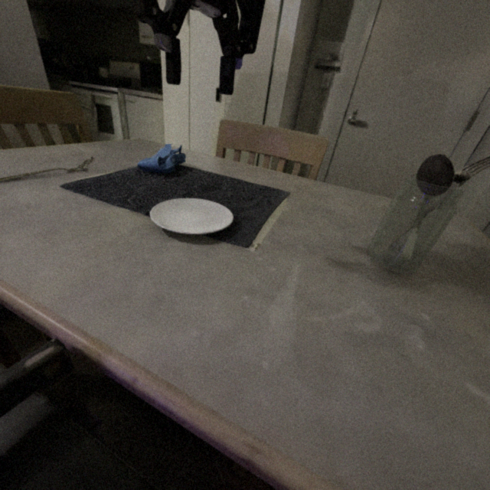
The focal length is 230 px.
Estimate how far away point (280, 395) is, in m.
0.18
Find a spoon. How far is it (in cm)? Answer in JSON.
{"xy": [440, 164], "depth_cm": 28.0}
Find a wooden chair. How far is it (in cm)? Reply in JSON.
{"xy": [48, 109], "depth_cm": 76.6}
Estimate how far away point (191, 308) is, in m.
0.24
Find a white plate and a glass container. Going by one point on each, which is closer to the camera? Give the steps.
White plate: pixel (194, 222), depth ≈ 38.9 cm
Glass container: pixel (429, 210), depth ≈ 29.5 cm
Compare the depths: 29.5 < 38.9
Closer to the camera: glass container
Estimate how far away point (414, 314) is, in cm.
27.7
